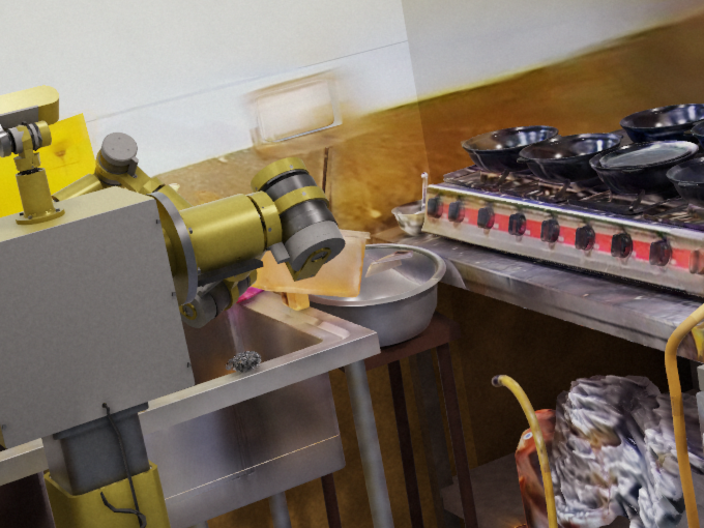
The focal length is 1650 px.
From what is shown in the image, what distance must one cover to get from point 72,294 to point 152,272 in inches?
4.85

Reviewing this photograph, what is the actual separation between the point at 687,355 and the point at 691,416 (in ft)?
1.46

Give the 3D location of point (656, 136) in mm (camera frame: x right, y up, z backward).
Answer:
(607, 255, -3278)

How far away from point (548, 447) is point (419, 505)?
1.441 feet

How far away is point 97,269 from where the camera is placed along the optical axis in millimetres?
2359

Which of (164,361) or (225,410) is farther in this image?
(225,410)

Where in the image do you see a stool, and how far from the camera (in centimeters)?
[429,338], 328.9 centimeters

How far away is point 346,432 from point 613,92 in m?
1.02

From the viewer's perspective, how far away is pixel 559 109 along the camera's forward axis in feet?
12.46

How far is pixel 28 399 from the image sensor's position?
2.34 metres

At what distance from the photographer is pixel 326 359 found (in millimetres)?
2915

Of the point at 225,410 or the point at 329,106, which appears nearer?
the point at 225,410

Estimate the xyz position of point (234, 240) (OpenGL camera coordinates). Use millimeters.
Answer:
(-177, 35, -2491)

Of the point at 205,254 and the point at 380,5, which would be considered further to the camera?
the point at 380,5

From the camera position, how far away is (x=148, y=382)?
2.42 meters

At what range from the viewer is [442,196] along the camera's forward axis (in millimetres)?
3420

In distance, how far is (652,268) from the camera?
2.84 meters

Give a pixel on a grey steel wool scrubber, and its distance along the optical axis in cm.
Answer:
[245,359], 287.8 cm

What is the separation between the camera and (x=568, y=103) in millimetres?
3809
